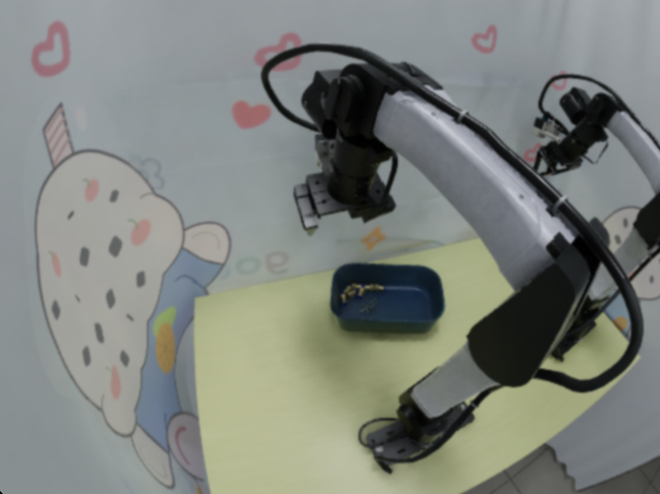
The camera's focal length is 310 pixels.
Compute the real length of the blue storage tray. Use centimeters. Round it. Just the number.
Answer:
25
What distance separates the blue storage tray from the camera in centimeters? Round it. Just the number.
Answer:
72
